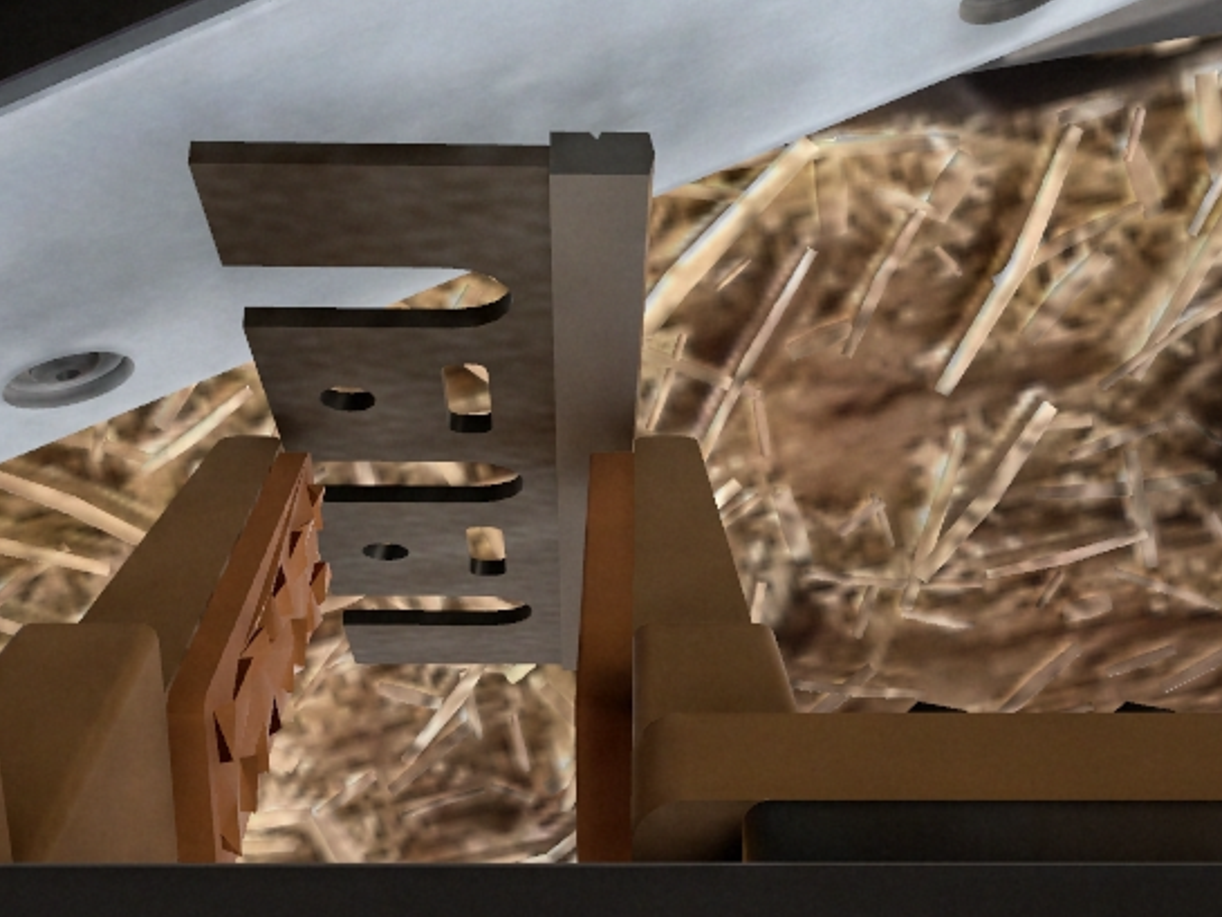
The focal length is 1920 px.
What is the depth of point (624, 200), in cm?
10.4
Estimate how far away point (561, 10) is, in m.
0.187
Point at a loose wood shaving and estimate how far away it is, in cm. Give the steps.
Pixel: (951, 380)
Opposite edges: (947, 396), (1082, 130)
Apparent size = √((1082 - 947)² + (396 - 130)²) = 298 px
Real size ≈ 4.5 cm
Depth = focal length · real size / apparent size = 1920 · 4.5 / 298 = 29.0 cm
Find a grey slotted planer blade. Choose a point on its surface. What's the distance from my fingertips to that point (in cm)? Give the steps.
Where the fingertips would meet: pixel (460, 530), depth ≈ 13.3 cm
Grey slotted planer blade: pixel (588, 245), depth ≈ 10.8 cm
Ahead = object depth - fingertip depth = 10.8 - 13.3 = -2.5 cm
Right of the fingertips ≈ 0.9 cm
Down from the fingertips ≈ -1.7 cm
Straight-line distance = √(ahead² + right² + down²) = √((-2.5)² + 0.9² + (-1.7)²) = 3.2 cm
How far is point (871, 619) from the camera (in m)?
0.318
